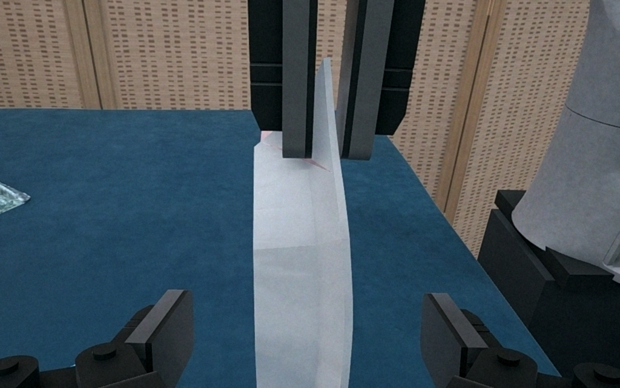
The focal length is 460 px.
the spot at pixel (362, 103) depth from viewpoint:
10 centimetres
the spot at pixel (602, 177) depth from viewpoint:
44 centimetres
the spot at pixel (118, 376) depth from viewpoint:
9 centimetres
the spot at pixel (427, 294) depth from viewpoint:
14 centimetres
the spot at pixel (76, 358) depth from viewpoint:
10 centimetres
